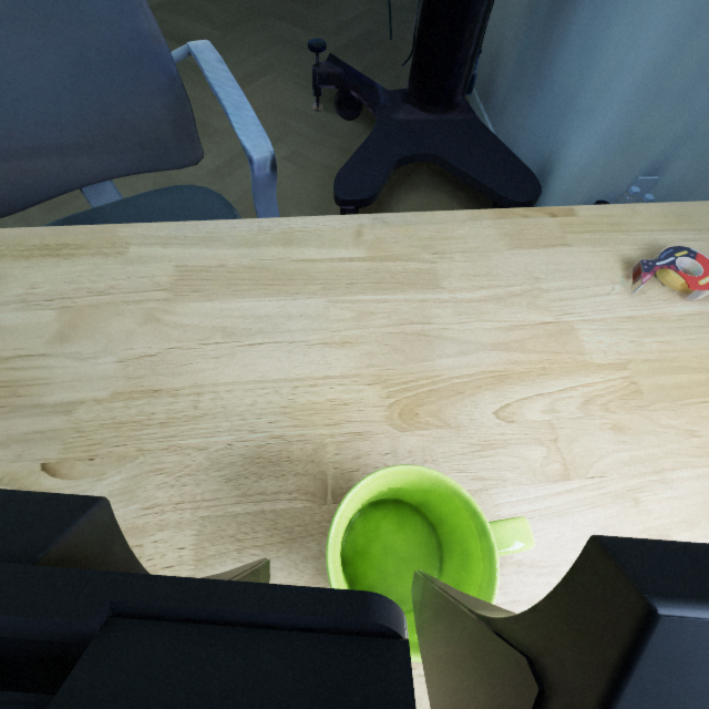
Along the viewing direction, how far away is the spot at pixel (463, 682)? approximately 8.6 cm
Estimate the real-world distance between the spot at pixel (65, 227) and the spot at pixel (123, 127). approximately 42.7 cm
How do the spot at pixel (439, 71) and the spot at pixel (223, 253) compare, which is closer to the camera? the spot at pixel (223, 253)
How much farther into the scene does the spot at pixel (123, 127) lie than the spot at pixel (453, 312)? approximately 32.8 cm
